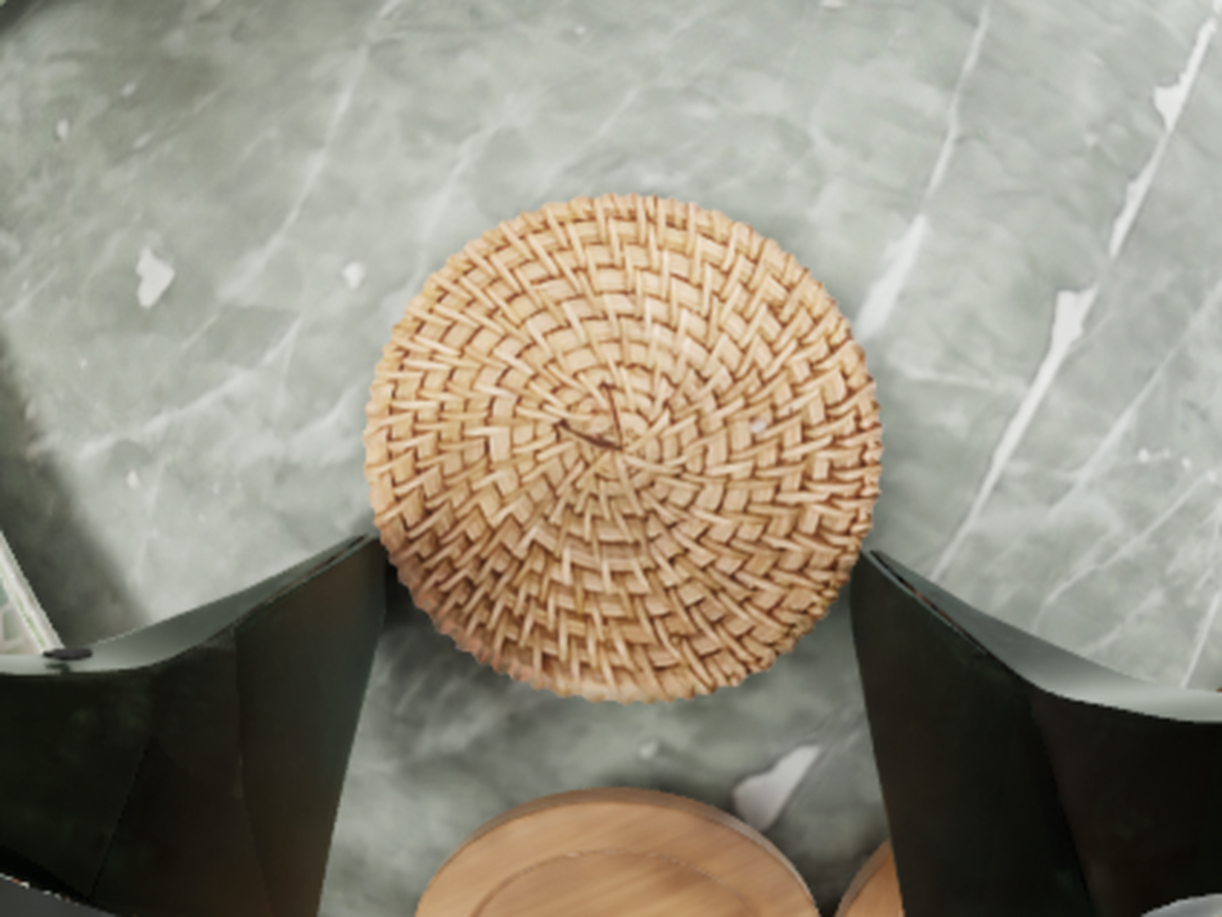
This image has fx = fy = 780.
From the viewpoint of this photo, the woven tan coaster located at (609, 508) is 14.5 cm away.
For the woven tan coaster located at (609, 508), the width is 10.0 cm.
